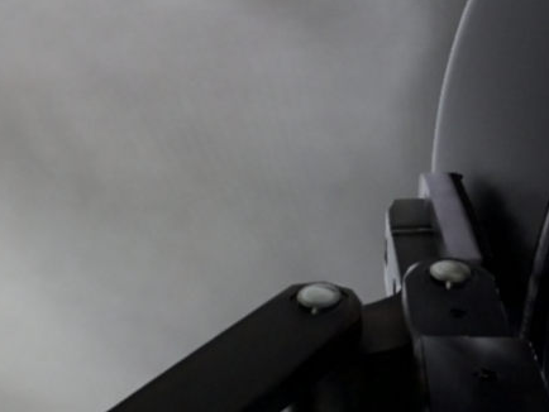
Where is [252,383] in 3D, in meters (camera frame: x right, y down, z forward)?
(-0.002, 0.020, 0.106)

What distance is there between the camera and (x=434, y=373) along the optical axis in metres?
0.097

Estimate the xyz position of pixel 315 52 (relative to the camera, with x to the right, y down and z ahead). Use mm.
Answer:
(11, -40, 241)

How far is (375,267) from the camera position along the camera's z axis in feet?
0.874

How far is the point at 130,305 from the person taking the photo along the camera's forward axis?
273 mm

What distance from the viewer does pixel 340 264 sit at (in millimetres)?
266

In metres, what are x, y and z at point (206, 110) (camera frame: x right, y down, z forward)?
(-0.018, -0.026, 0.248)

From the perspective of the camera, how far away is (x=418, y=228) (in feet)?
0.497

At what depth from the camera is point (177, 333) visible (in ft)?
0.906

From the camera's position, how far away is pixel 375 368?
0.393 feet

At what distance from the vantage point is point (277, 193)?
10.15 inches

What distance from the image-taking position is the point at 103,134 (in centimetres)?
25.2

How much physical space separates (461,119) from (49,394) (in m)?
0.168
